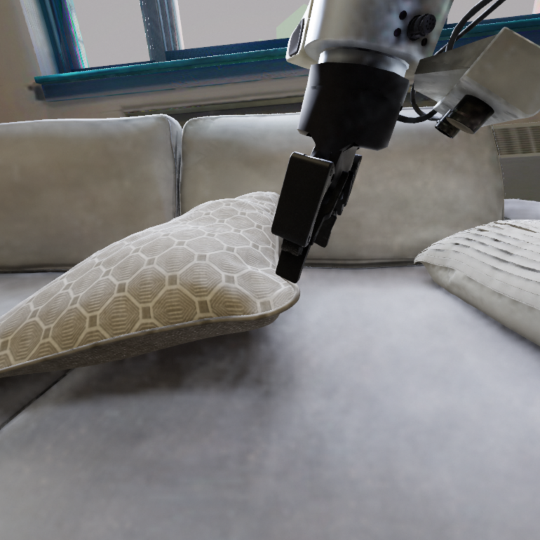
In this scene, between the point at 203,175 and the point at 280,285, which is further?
the point at 203,175

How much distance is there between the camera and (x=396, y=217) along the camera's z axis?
0.635 meters

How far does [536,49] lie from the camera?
0.094 meters

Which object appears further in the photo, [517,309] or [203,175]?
[203,175]

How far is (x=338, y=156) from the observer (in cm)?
16.6

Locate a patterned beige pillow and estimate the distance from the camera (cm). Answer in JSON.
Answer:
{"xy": [177, 304], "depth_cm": 25.8}

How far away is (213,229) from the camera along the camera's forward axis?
1.200 ft

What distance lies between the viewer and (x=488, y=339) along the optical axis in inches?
14.42

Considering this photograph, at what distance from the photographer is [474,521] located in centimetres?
20.5

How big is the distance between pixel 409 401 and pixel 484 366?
0.403 ft

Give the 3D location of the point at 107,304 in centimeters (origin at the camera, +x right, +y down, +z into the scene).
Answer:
(-17.7, 3.1, 27.6)

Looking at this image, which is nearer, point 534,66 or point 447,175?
point 534,66

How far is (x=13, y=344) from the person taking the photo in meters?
0.296

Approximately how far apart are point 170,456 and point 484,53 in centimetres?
36.1

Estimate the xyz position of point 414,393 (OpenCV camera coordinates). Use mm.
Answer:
(158, 128, 293)

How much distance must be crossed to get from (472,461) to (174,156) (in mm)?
874

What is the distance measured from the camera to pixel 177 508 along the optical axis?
8.88 inches

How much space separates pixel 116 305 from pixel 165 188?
22.55 inches
